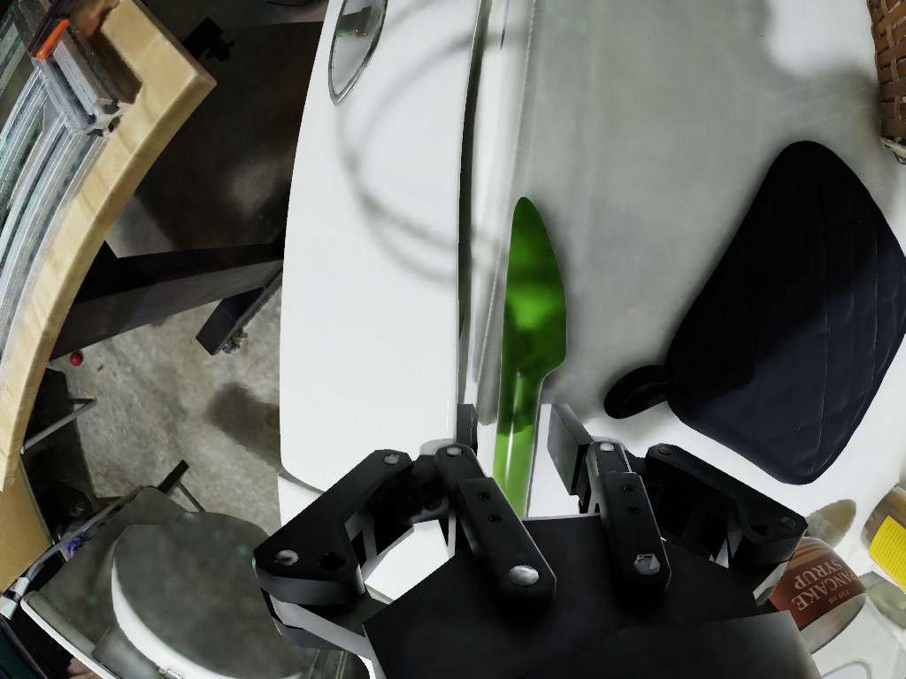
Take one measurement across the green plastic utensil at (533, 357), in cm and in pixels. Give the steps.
Actual size ≈ 2.5 cm
Endpoints: (500, 355), (564, 360)
Size in pixels = sqrt((564 - 500)^2 + (360 - 355)^2) = 64 px
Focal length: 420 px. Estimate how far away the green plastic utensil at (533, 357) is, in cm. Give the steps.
Depth = focal length * actual size / size in pixels = 420 * 2.5 / 64 = 16.4 cm
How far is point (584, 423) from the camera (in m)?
0.17
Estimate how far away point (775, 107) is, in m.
0.14
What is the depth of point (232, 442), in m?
1.18
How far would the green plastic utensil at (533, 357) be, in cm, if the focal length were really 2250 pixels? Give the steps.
Depth = focal length * actual size / size in pixels = 2250 * 2.5 / 64 = 87.9 cm
